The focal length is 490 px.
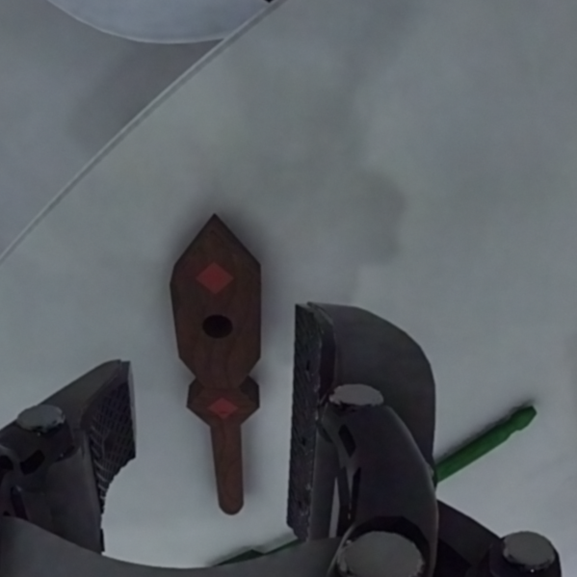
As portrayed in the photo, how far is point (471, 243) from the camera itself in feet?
0.444

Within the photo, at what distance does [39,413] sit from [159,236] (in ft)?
0.224

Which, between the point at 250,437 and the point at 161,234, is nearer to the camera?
the point at 161,234

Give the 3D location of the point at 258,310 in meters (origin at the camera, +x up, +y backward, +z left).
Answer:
(-0.006, -0.131, 0.008)

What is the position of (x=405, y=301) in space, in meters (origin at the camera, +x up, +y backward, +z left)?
(-0.004, -0.146, -0.035)

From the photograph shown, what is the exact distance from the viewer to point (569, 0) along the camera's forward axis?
9.5cm

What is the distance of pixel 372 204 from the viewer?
0.414 ft

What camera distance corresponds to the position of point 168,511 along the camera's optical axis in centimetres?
21.1

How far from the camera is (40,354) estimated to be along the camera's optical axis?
0.491 feet

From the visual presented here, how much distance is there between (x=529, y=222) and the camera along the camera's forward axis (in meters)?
0.132

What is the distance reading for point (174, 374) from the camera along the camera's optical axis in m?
0.157

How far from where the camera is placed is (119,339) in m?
0.147

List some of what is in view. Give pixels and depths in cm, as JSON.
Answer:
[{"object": "post", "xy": [228, 263], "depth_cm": 12.1}, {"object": "green rod", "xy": [512, 425], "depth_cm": 18.0}]

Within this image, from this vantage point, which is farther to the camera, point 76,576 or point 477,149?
point 477,149

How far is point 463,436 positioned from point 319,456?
0.143m

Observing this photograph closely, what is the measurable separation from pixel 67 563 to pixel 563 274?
0.514 ft

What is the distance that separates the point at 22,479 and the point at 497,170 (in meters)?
0.128

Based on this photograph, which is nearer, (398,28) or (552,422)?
(398,28)
